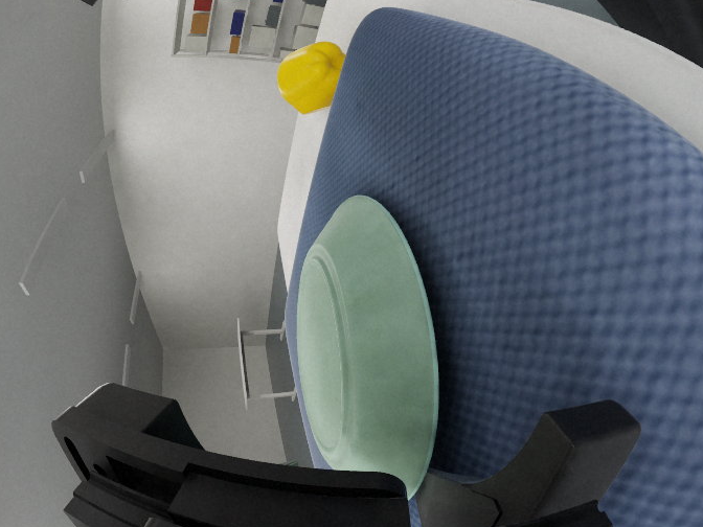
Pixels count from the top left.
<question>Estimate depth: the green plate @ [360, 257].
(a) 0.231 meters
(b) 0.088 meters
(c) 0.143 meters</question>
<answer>c</answer>
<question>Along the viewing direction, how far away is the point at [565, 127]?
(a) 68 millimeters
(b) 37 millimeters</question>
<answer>a</answer>
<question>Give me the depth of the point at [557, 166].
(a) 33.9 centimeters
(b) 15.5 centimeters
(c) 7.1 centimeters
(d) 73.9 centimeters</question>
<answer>c</answer>
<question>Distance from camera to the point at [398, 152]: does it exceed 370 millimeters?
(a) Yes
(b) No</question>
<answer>b</answer>
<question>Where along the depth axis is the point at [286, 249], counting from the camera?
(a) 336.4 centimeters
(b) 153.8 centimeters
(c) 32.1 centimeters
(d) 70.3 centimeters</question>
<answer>d</answer>
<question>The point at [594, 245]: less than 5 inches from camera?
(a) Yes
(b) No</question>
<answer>a</answer>
